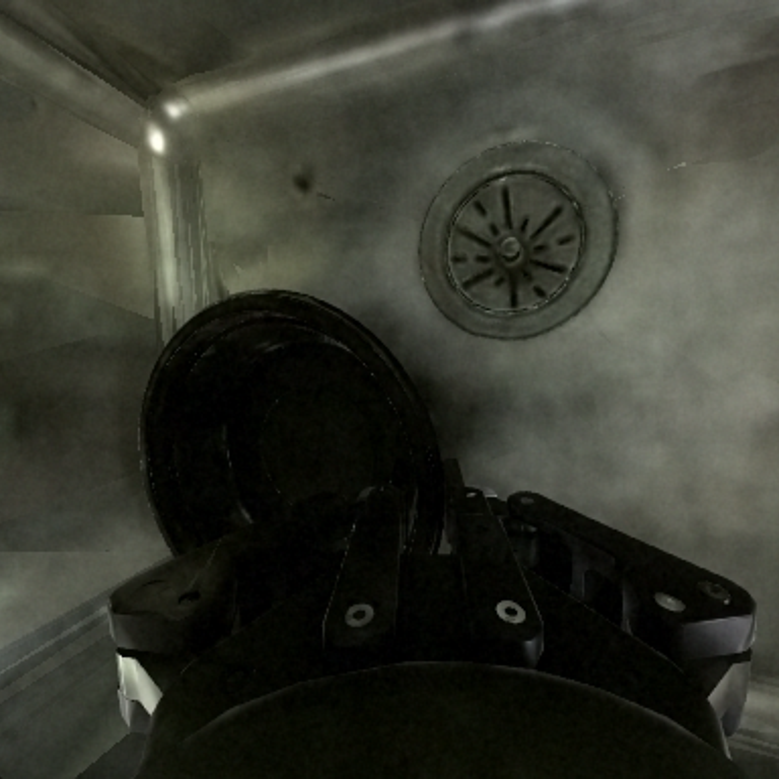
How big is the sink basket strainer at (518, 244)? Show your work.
Physical size ≈ 8.2 cm
Edges: (446, 244), (582, 244)
Size in the image = 582 − 446 = 136 px
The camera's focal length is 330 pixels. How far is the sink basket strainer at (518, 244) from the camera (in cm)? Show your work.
Distance from the camera = focal length × physical size ÷ size in the image = 330 × 8.2 ÷ 136 = 19.9 cm
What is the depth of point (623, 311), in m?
0.183
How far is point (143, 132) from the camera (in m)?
0.234
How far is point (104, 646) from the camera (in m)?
0.214
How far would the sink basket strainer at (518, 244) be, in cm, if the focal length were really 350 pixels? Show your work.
Distance from the camera = focal length × physical size ÷ size in the image = 350 × 8.2 ÷ 136 = 21.1 cm
